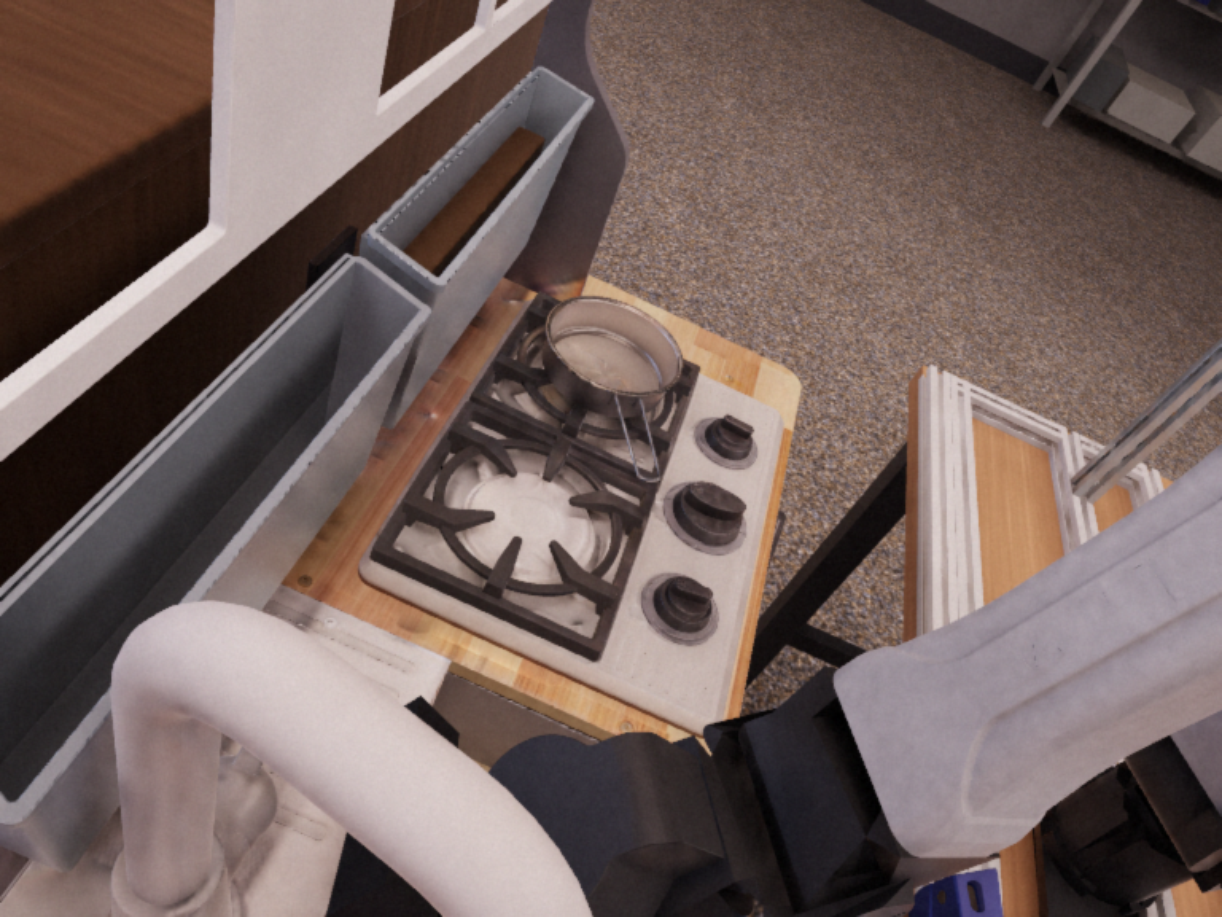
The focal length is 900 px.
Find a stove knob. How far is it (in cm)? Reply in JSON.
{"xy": [710, 502], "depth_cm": 56.9}
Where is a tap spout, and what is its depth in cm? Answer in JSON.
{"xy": [330, 729], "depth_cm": 17.8}
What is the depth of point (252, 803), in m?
0.341
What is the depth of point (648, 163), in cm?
208.2
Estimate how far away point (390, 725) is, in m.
0.182
